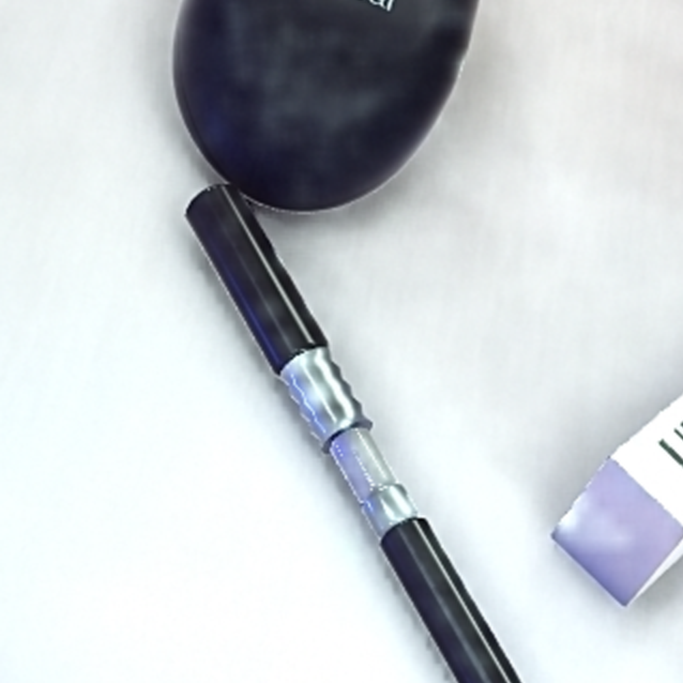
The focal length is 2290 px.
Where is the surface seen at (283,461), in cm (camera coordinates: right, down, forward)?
(-1.1, 2.2, 42.4)

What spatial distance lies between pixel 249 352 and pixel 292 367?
1.3 centimetres

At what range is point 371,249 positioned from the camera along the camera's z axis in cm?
46.5

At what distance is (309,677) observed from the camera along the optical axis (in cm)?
39.6

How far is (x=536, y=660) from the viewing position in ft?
1.366

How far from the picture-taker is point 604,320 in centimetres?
47.7

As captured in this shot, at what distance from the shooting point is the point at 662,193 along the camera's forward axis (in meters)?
0.509

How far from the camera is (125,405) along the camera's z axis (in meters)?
0.418

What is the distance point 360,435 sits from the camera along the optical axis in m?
0.421

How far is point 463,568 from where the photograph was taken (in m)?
0.423

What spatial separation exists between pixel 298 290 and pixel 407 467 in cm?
4.4

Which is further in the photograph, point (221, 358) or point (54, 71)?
point (54, 71)

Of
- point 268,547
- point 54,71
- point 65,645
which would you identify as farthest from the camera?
point 54,71

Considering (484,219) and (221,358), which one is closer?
(221,358)

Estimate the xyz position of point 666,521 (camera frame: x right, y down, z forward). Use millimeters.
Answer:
(59, 33, 413)

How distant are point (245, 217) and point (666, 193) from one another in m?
0.115

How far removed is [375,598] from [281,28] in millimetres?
115

